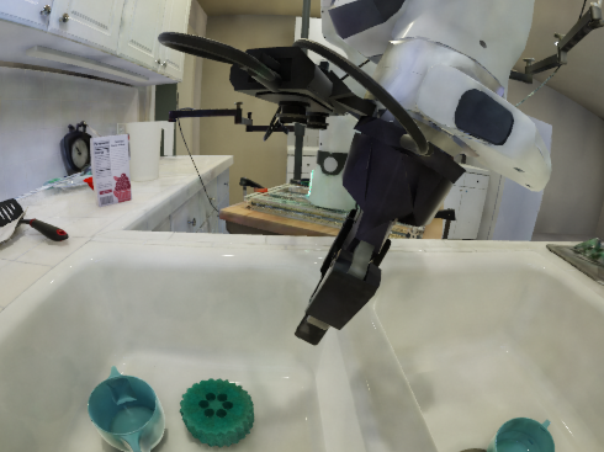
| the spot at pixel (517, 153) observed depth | 9.3 cm |
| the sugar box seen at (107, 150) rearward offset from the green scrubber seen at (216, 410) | 25.1 cm |
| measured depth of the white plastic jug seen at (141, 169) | 83.4 cm |
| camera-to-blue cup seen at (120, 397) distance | 29.2 cm |
